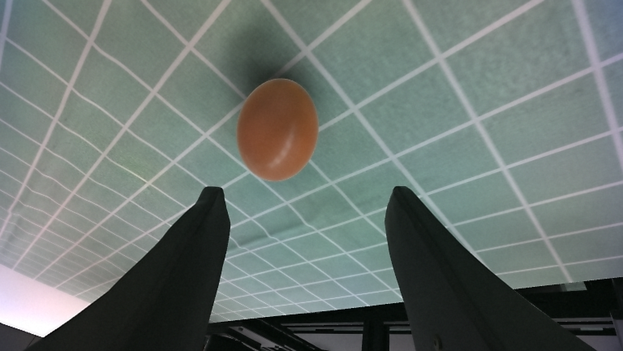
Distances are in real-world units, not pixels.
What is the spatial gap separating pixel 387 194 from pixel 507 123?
0.265 ft

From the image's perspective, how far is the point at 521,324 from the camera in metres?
0.055

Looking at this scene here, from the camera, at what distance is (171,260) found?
0.070 meters

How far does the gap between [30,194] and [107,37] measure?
26.0 cm

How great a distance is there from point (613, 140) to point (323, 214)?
0.169 meters

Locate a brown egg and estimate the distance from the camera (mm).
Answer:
[277,124], 132 mm

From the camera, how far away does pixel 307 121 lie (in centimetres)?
13.7

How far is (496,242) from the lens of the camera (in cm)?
21.7

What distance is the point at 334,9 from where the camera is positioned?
12.8 centimetres

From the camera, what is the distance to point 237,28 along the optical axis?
5.62 inches

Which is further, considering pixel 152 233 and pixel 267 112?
pixel 152 233

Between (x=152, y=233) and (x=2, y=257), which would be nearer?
(x=152, y=233)

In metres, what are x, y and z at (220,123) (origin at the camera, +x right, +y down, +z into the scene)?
(-0.057, -0.032, 0.187)

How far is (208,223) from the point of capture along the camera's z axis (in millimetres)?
86

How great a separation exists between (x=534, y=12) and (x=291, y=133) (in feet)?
0.349

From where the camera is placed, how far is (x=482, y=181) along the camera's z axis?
0.178m

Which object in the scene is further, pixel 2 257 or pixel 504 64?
pixel 2 257

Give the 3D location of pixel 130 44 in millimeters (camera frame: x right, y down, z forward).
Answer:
(-98, -71, 161)
